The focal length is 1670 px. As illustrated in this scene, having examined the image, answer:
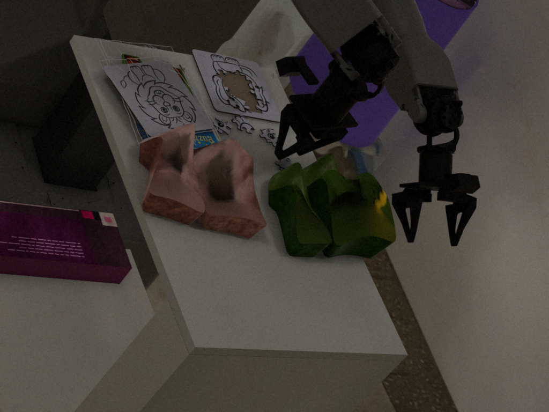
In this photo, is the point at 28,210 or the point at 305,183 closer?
the point at 305,183

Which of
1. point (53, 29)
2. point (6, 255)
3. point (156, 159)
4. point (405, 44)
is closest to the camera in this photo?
point (156, 159)

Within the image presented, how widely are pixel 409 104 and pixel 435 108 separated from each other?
5.1 cm

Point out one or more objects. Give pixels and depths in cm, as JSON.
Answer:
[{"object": "green block", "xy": [306, 223], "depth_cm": 239.4}, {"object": "puzzle", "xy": [157, 96], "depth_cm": 243.1}, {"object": "pink block", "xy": [218, 159], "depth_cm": 238.9}, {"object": "purple box", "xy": [77, 237], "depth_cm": 281.9}]

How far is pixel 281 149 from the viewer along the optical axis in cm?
248.8

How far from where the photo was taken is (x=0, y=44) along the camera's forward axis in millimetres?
3270

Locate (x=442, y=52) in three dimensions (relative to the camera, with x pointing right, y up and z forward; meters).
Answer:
(0.295, 0.269, 2.933)

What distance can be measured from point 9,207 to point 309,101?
2.005ft

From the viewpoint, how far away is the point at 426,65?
113.79 inches

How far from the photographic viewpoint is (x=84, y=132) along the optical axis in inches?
126.70

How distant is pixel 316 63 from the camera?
3.898 metres

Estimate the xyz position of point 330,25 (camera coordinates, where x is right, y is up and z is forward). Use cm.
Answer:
(7.8, 25.3, 233.7)

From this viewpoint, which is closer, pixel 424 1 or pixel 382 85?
pixel 382 85

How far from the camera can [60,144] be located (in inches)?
128.71

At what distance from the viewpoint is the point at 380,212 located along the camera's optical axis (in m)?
2.475

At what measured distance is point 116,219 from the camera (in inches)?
131.73

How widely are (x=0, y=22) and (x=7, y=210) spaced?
0.659 meters

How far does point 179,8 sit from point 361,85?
665 millimetres
